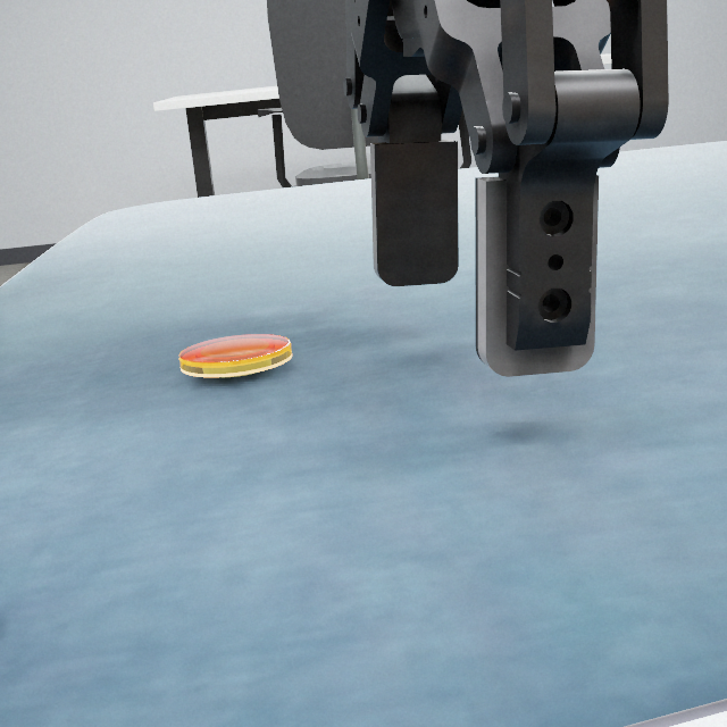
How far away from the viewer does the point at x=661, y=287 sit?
349 mm
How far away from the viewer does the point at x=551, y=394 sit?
256 mm
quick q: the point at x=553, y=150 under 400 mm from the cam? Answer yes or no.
Yes
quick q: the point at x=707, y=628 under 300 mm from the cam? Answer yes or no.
Yes
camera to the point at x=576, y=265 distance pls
211 mm
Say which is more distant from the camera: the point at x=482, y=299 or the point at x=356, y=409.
The point at x=356, y=409
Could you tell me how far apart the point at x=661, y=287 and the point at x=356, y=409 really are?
132 mm
